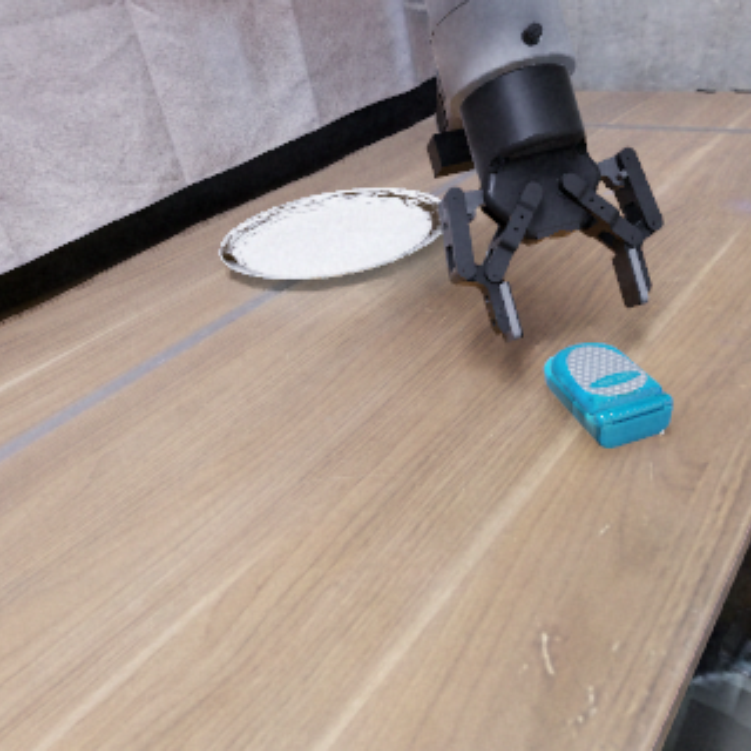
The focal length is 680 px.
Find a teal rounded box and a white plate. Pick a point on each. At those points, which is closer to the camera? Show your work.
Teal rounded box: pixel (576, 379), depth ≈ 43.2 cm
White plate: pixel (292, 245), depth ≈ 77.0 cm
Compare the depths: 43.2 < 77.0
Answer: teal rounded box
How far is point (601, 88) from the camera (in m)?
1.236
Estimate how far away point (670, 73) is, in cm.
115.4
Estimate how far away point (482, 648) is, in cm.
31.4
